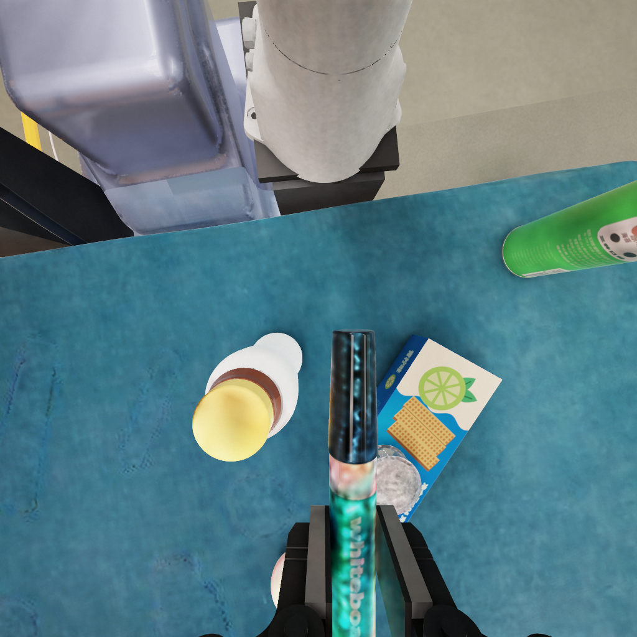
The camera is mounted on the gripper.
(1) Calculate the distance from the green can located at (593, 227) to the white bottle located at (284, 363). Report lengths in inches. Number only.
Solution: 11.2
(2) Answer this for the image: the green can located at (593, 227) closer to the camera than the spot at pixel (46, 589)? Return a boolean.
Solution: true
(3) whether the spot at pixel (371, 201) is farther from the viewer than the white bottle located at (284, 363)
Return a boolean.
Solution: true
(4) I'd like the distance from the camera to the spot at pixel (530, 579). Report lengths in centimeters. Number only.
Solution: 37.9
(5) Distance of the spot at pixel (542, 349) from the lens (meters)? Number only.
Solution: 0.371
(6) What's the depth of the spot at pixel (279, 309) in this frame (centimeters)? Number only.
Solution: 35.9
